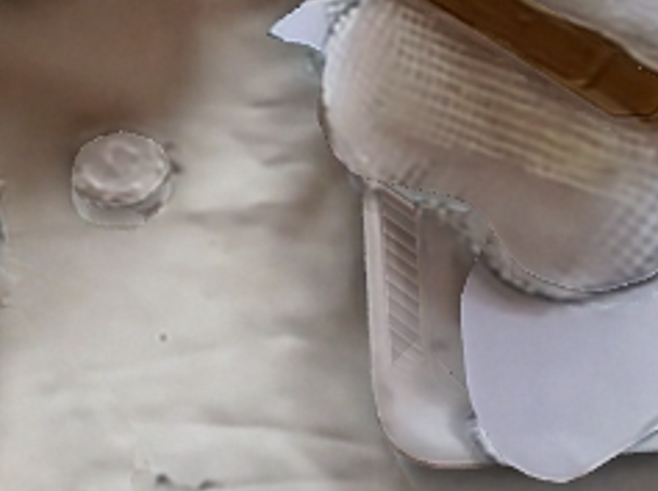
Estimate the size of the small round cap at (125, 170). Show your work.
Real size: about 3.3 cm
Endpoints: (72, 170), (166, 170)
Size in the image = 166 - 72 = 94 px
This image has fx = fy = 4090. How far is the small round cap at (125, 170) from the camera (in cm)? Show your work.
Distance = focal length * real size / size in the image = 4090 * 3.3 / 94 = 143.6 cm
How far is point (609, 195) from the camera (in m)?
1.397
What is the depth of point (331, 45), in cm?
142.0
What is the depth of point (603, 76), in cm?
140.8
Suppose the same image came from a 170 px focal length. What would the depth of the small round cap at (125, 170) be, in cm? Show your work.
Distance = focal length * real size / size in the image = 170 * 3.3 / 94 = 6.0 cm
